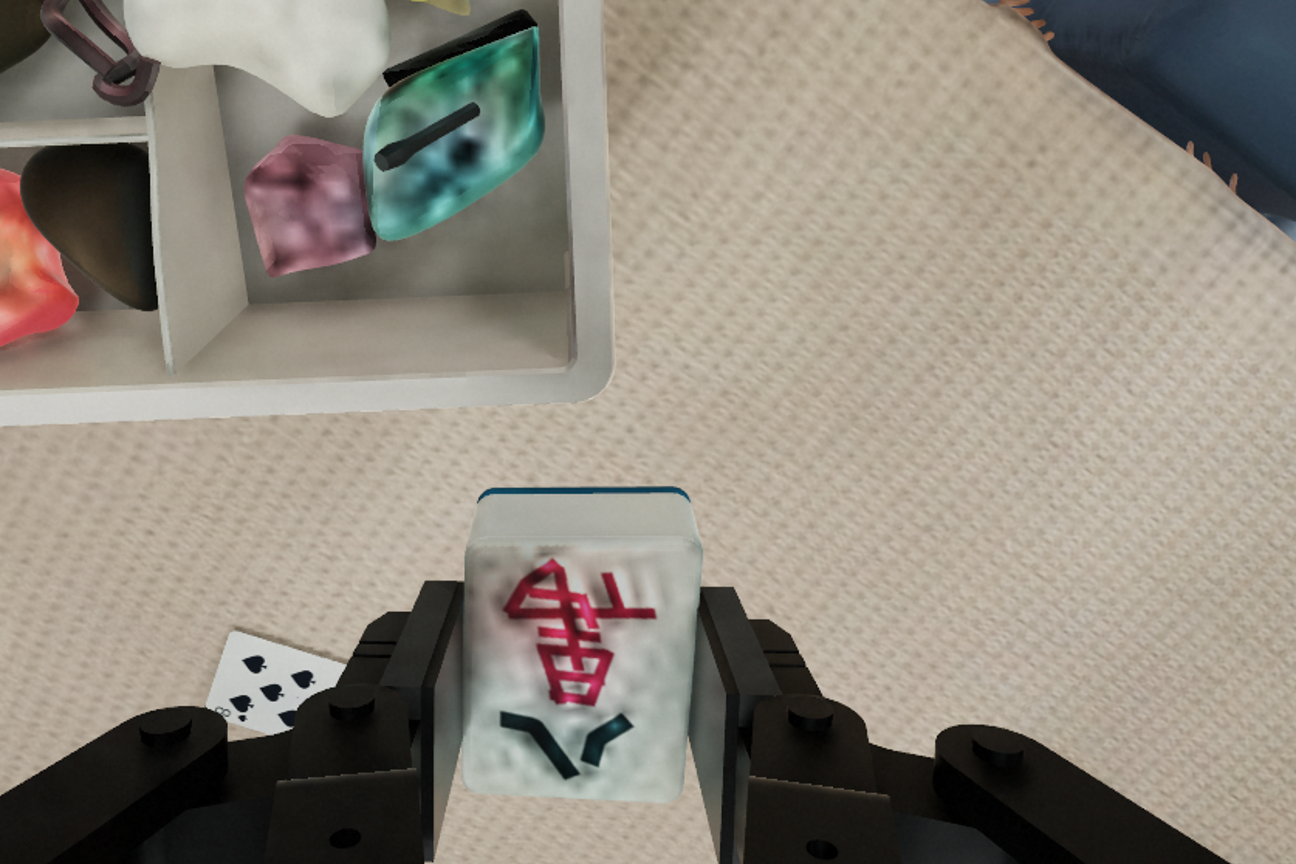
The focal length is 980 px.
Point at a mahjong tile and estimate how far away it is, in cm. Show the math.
Position in the image: (545, 573)
Endpoints: (577, 798), (585, 486)
Size in the image = sqrt((585 - 577)**2 + (798 - 486)**2) = 312 px
True size ~ 4.6 cm
Distance from the camera = focal length * true size / size in the image = 980 * 4.6 / 312 = 14.4 cm
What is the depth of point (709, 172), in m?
0.422
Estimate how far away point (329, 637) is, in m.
0.496
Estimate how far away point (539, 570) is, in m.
0.138
